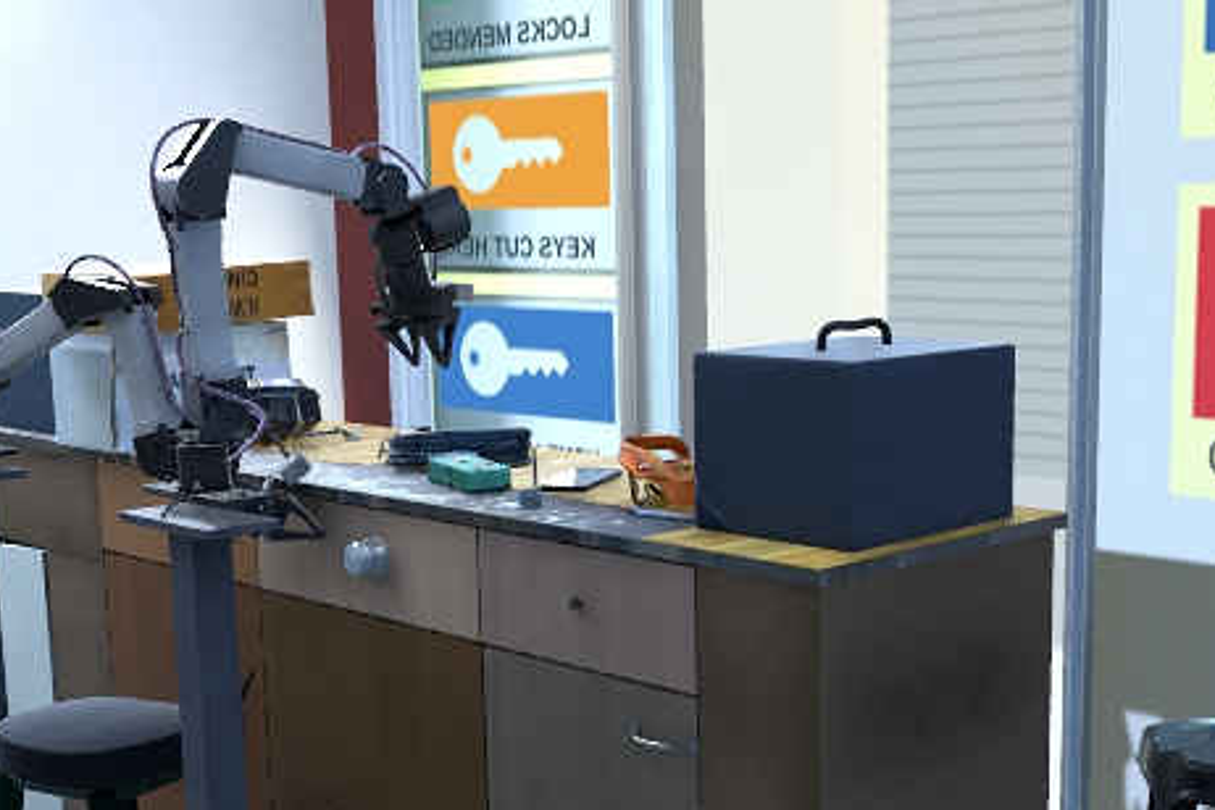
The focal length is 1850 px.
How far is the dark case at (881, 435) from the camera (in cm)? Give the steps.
Real size ≈ 39.1 cm
Edges: (694, 435), (1014, 435)
Size in pixels = 1014 − 694 = 320 px
Depth = focal length × real size ÷ size in pixels = 1850 × 39.1 ÷ 320 = 226.0 cm
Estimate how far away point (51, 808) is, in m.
3.419
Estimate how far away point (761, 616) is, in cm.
207.2
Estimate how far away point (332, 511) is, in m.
2.648
